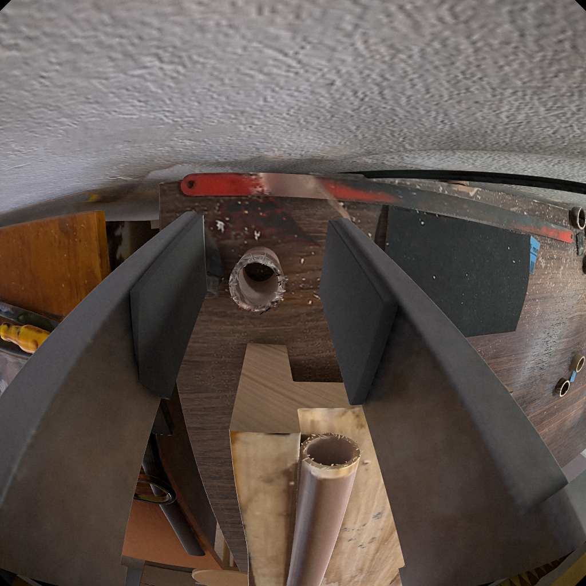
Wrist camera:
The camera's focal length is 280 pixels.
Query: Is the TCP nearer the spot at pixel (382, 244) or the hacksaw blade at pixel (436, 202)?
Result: The spot at pixel (382, 244).
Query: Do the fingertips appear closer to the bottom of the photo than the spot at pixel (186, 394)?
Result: No.
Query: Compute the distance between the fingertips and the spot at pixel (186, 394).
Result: 11.6 centimeters.
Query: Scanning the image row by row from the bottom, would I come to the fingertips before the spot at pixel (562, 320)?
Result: No.
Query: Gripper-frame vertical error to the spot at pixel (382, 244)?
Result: Down: 1.5 centimeters.
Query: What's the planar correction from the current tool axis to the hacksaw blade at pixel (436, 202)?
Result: Right: 9.7 centimeters and up: 1.0 centimeters.
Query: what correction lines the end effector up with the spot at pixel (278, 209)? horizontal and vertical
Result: Right: 0.6 centimeters and up: 0.3 centimeters.
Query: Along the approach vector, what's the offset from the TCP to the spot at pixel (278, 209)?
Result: 5.3 centimeters.
